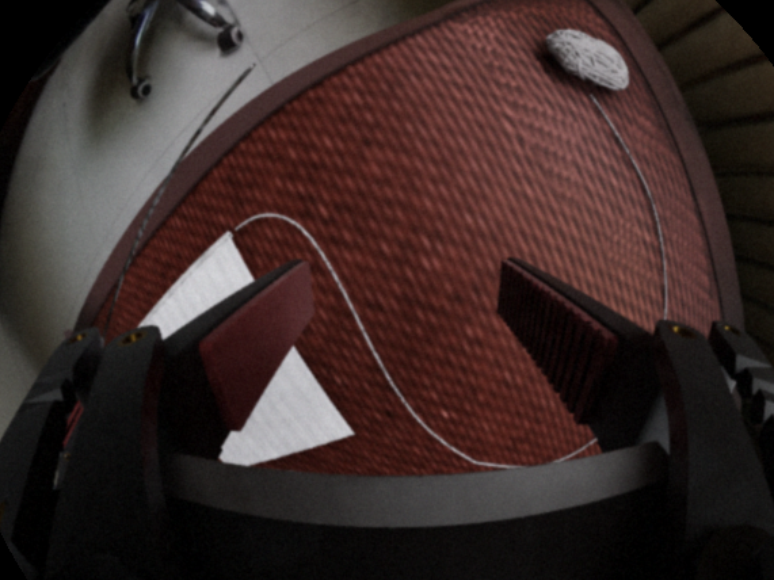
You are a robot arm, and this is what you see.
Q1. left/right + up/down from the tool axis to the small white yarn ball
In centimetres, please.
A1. right 11.8, up 12.3

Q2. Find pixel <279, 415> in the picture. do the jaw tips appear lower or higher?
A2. higher

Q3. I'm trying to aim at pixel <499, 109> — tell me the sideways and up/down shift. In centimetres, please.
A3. right 5.4, up 8.9

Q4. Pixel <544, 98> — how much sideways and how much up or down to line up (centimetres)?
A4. right 8.2, up 10.1

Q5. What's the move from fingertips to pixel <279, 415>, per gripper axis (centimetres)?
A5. left 9.8, down 12.1, forward 6.1

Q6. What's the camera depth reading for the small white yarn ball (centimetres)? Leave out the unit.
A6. 10.3

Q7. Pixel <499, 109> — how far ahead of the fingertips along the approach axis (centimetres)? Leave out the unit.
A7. 5.9

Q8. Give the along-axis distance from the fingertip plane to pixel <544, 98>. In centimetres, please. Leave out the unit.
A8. 5.6

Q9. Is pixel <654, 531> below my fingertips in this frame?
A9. yes

